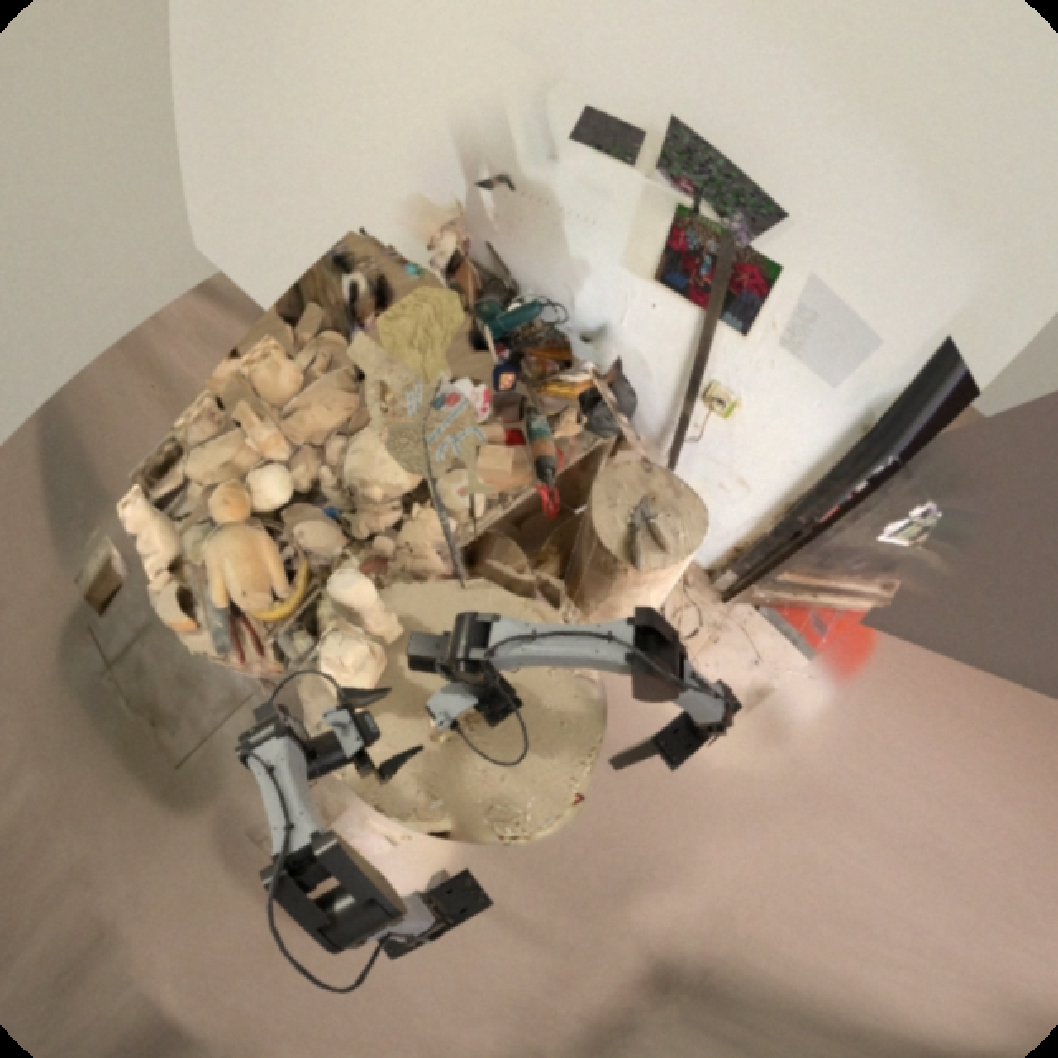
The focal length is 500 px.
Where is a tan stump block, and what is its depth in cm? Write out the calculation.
Pixel: (624, 485)
Edge pixels: (578, 533), (688, 565)
Apparent size = sqrt((688 - 578)^2 + (565 - 533)^2) = 115 px
Actual size ≈ 30.5 cm
Depth = focal length * actual size / apparent size = 500 * 30.5 / 115 = 132.6 cm
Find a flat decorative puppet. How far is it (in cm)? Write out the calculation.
Pixel: (440, 432)
Edge pixels: (385, 447), (481, 429)
Apparent size = sqrt((481 - 385)^2 + (447 - 429)^2) = 98 px
Actual size ≈ 15.9 cm
Depth = focal length * actual size / apparent size = 500 * 15.9 / 98 = 81.1 cm
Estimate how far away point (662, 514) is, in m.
1.217
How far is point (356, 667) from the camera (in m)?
0.743
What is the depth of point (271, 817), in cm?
40.3
